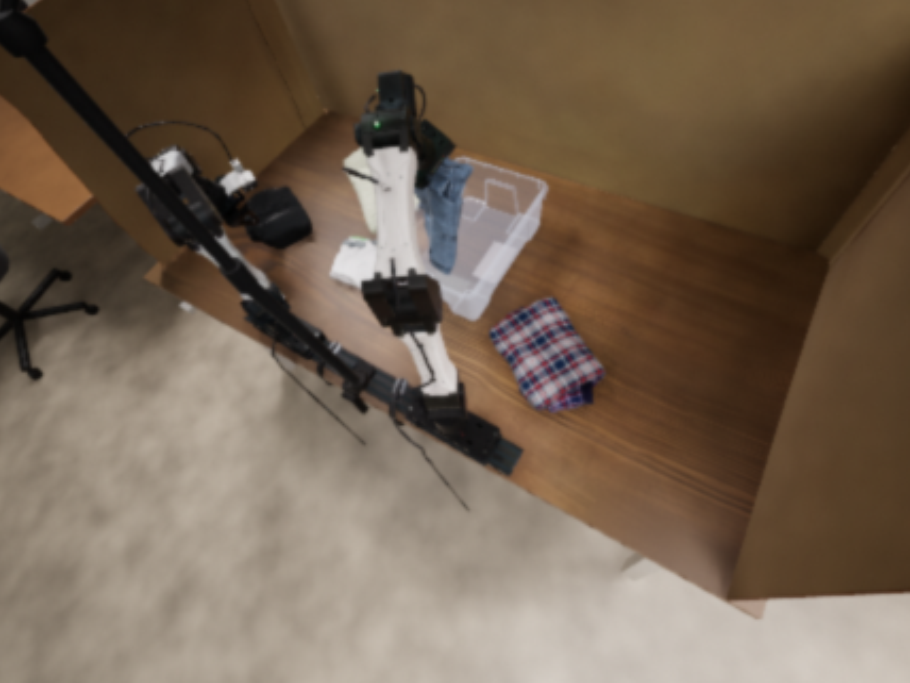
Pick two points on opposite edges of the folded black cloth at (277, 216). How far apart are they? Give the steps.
Actual size ≈ 17.5 cm
Edge pixels: (247, 232), (301, 205)
Apparent size = √((301 - 247)² + (232 - 205)²) = 60 px
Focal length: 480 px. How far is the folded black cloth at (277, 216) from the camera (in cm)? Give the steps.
Depth = focal length × actual size / apparent size = 480 × 17.5 / 60 = 140.0 cm
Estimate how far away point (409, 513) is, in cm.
167.8
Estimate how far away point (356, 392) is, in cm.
109.6
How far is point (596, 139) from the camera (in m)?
1.209
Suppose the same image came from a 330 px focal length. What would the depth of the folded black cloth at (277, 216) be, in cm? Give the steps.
Depth = focal length × actual size / apparent size = 330 × 17.5 / 60 = 96.2 cm
